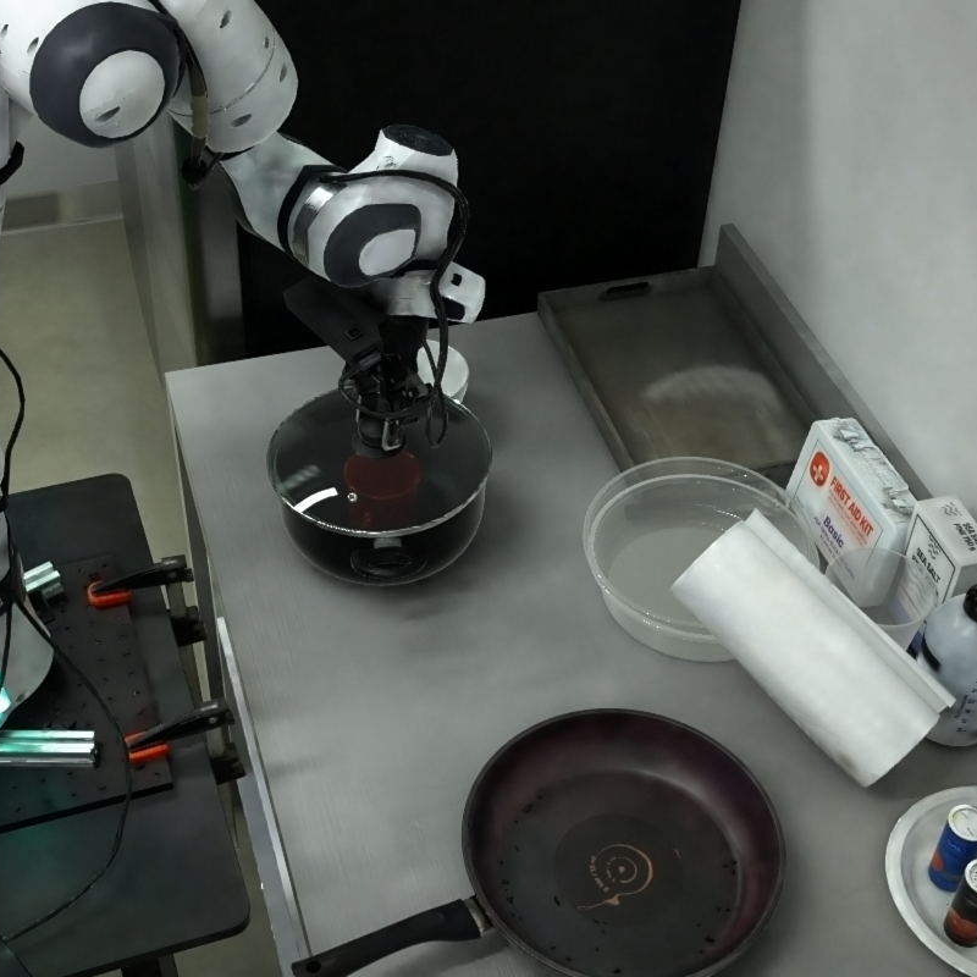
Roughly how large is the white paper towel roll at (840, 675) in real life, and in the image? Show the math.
Real size: about 28.0 cm
Endpoints: (710, 545), (913, 748)
Size in pixels = sqrt((913 - 710)^2 + (748 - 545)^2) = 287 px
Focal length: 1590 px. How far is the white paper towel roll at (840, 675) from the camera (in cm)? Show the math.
Distance from the camera = focal length * real size / size in pixels = 1590 * 28.0 / 287 = 155.1 cm
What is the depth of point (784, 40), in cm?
197.3
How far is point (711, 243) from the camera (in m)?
2.303
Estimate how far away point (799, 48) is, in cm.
194.0
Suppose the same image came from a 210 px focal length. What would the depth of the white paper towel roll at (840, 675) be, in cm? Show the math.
Distance from the camera = focal length * real size / size in pixels = 210 * 28.0 / 287 = 20.5 cm
